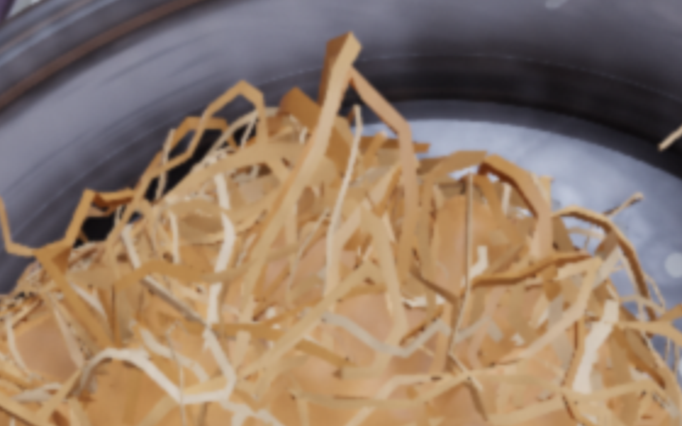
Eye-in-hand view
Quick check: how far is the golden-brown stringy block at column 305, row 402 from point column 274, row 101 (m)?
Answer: 0.17
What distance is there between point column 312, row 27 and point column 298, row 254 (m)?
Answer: 0.12
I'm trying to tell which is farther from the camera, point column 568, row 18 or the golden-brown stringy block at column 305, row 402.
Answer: point column 568, row 18
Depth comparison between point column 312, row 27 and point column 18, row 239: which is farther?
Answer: point column 18, row 239
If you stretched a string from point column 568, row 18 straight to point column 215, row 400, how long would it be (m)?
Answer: 0.14
